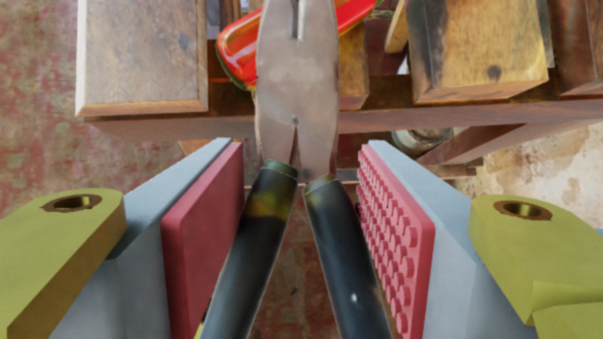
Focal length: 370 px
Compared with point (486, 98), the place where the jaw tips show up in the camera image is lower.
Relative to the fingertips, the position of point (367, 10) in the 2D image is higher.
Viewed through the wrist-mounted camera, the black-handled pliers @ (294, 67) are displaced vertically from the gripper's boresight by 31 mm up.
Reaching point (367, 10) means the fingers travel 29 mm right, 55 mm up and 75 mm forward.
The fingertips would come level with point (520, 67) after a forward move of 79 mm.
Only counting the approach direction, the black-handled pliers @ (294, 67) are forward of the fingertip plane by 10 mm.
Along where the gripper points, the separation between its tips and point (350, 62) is 79 mm.
